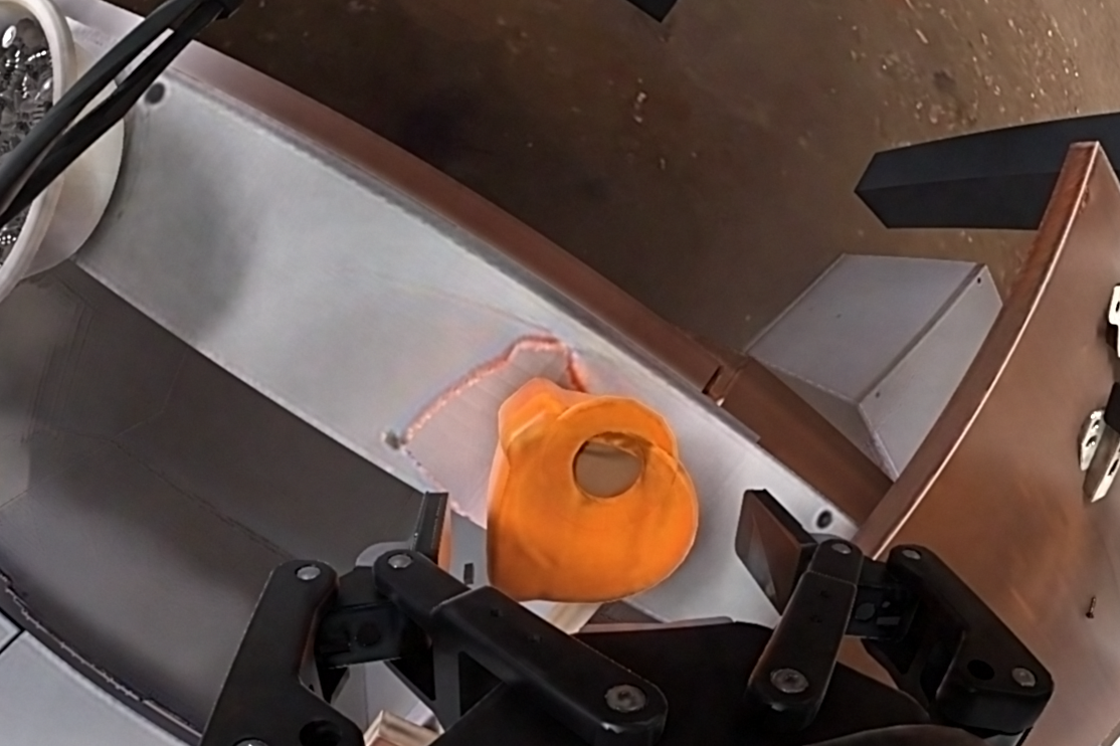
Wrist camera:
the orange tape measure_width ... 0.060 metres
the orange tape measure observed depth ... 0.152 metres
